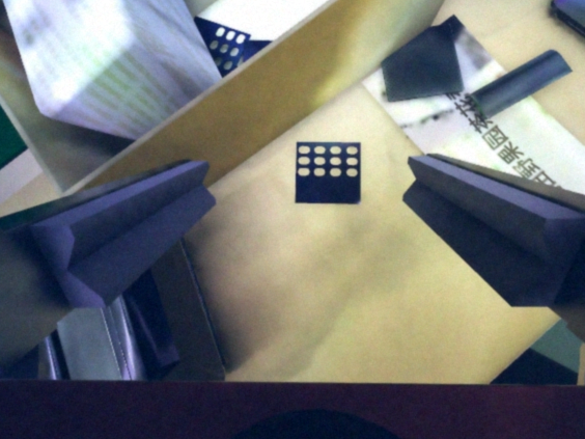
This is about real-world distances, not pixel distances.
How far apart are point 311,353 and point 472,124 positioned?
7.78 inches

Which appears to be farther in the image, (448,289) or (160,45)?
(448,289)

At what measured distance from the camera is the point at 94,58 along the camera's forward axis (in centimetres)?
9.1

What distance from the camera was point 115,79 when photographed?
0.098 meters

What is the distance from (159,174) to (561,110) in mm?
260

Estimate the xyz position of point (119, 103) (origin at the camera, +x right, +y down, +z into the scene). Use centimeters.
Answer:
(-7.6, -5.2, 10.7)

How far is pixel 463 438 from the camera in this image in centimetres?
1.2

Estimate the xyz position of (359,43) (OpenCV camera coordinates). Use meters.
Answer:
(0.038, -0.099, 0.125)

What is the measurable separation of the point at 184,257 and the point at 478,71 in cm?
24.6

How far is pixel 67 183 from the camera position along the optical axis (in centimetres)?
9.5

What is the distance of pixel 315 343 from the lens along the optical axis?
0.534 feet

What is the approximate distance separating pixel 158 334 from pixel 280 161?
12.5 centimetres

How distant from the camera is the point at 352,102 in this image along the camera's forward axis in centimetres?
16.8

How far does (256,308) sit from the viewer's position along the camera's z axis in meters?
0.167

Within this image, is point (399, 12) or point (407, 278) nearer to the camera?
point (399, 12)

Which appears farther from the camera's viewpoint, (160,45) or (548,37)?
(548,37)

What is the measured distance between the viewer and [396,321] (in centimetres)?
15.9
